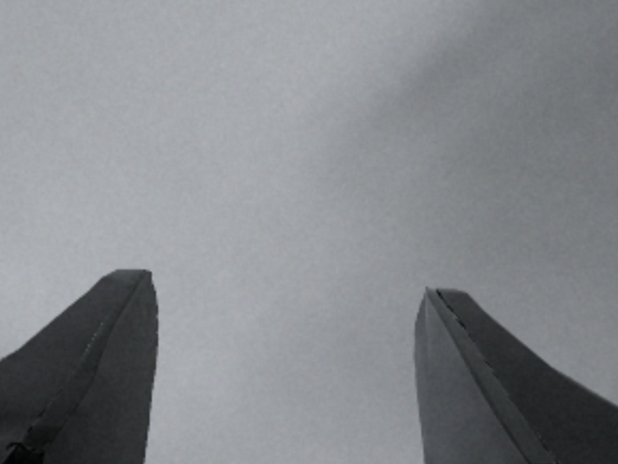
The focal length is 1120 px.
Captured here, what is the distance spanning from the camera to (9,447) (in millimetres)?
86

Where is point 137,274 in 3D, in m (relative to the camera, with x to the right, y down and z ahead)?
(-0.022, 0.006, 0.145)

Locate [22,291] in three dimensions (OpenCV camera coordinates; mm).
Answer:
(-82, 17, 317)

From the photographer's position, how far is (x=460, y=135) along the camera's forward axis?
0.24m

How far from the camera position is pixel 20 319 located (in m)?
0.32

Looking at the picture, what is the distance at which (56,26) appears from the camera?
269 mm

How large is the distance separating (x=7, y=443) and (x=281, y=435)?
217 millimetres

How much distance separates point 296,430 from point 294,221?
0.209 feet

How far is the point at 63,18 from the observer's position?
267mm

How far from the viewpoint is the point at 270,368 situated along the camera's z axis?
291 millimetres

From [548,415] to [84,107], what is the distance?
20.1 centimetres

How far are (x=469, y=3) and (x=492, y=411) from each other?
140mm

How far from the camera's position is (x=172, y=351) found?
0.30 meters

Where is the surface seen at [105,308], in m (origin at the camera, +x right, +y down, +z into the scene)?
(-0.023, 0.009, 0.128)

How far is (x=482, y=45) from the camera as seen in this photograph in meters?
0.23

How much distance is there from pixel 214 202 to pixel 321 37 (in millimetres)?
54

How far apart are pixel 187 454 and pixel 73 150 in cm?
9.5

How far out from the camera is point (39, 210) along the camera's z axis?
299 mm
